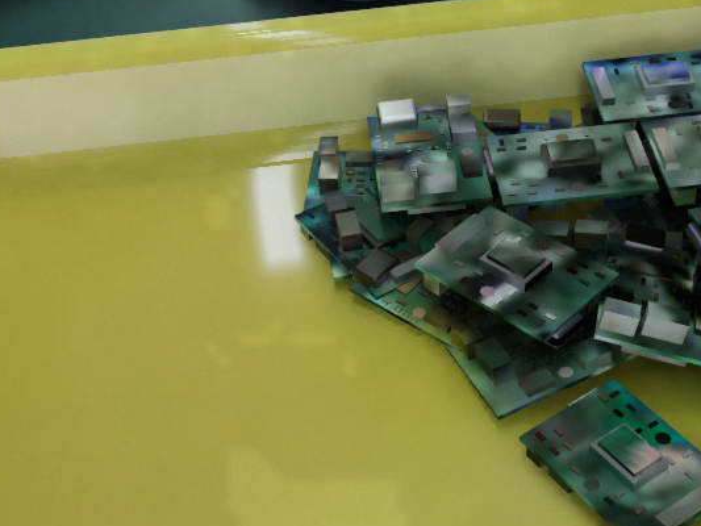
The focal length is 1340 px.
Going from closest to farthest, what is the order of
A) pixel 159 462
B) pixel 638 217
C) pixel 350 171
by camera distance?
pixel 159 462 → pixel 638 217 → pixel 350 171

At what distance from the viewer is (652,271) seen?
0.26 metres

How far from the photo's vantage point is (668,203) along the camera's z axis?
289mm

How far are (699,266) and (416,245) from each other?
0.191 ft

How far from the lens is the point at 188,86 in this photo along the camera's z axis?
312mm

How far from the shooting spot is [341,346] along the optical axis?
269 millimetres

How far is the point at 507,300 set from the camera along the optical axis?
254mm

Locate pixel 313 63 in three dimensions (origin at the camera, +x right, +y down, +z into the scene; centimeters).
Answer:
(-0.9, -4.6, 31.2)

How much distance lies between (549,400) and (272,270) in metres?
0.07

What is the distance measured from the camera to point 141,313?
11.03 inches

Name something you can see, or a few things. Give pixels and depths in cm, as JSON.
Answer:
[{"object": "green circuit board", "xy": [412, 142], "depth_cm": 29.1}]

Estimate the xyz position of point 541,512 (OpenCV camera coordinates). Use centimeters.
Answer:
(3.4, 4.4, 23.6)

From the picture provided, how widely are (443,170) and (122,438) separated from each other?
0.277 ft

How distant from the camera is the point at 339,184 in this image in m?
0.30

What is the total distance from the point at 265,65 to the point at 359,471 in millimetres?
109

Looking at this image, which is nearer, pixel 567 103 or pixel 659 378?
pixel 659 378

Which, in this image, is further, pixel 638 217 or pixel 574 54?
pixel 574 54

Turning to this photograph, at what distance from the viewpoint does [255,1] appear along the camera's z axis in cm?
37.7
